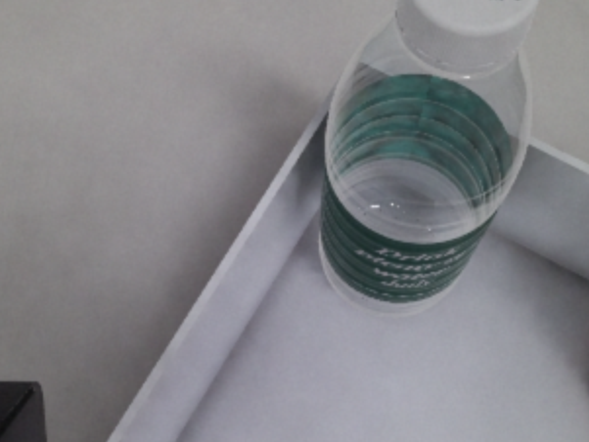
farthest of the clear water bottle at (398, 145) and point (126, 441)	point (126, 441)
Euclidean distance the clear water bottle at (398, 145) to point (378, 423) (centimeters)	15.2
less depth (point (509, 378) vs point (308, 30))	point (509, 378)
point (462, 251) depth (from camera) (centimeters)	29.7
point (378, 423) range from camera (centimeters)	35.2
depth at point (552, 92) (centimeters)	41.2
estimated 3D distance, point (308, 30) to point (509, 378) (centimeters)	18.4
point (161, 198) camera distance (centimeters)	39.2
